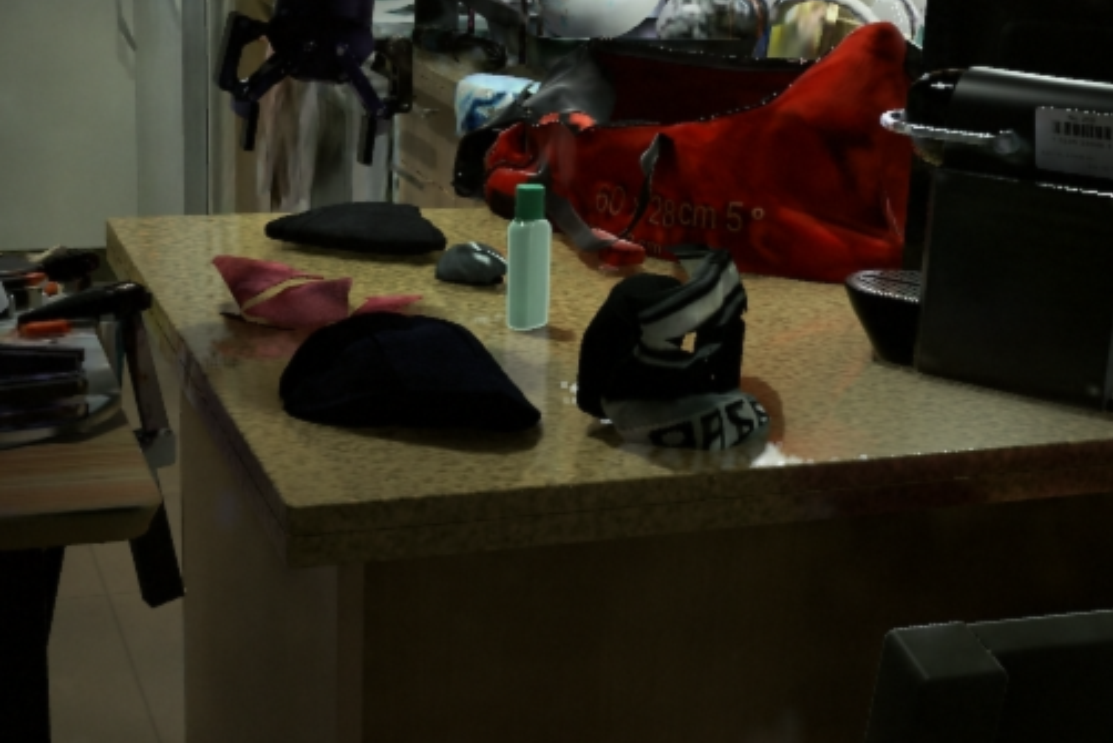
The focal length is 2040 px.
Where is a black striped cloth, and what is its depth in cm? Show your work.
Location: (648, 378)
Opposite edges: (647, 273), (680, 447)
Size in the image = sqrt((680 - 647)^2 + (447 - 273)^2) = 177 px
Actual size: about 12.8 cm
Distance = focal length * actual size / size in the image = 2040 * 12.8 / 177 = 147.5 cm
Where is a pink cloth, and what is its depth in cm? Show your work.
Location: (309, 307)
Opposite edges: (224, 281), (347, 306)
Size in the image = sqrt((347 - 224)^2 + (306 - 281)^2) = 126 px
Actual size: about 10.0 cm
Distance = focal length * actual size / size in the image = 2040 * 10.0 / 126 = 161.9 cm
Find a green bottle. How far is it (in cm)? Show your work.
Location: (535, 273)
Opposite edges: (526, 330), (530, 219)
Size in the image = sqrt((530 - 526)^2 + (330 - 219)^2) = 111 px
Actual size: about 8.9 cm
Distance = focal length * actual size / size in the image = 2040 * 8.9 / 111 = 163.6 cm
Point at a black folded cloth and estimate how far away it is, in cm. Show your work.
Location: (342, 231)
Opposite edges: (264, 228), (438, 228)
Size in the image = 438 - 264 = 174 px
Actual size: about 16.0 cm
Distance = focal length * actual size / size in the image = 2040 * 16.0 / 174 = 187.6 cm
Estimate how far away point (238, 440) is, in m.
1.358
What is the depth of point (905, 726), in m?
0.621
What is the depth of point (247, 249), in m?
1.861
